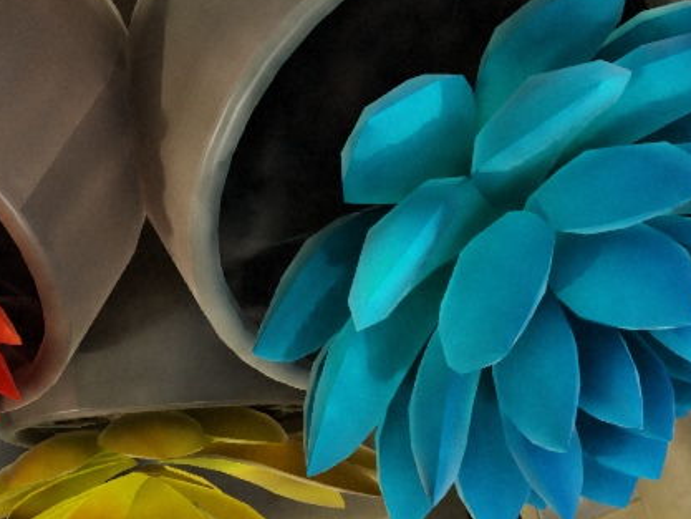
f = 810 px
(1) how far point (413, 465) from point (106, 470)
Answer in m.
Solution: 0.065 meters
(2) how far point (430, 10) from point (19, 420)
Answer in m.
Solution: 0.076 meters
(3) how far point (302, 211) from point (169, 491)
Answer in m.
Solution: 0.058 meters
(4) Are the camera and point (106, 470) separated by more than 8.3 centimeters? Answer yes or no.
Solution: Yes
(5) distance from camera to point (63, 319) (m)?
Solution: 0.070 meters
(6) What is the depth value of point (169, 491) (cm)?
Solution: 11.2 centimeters
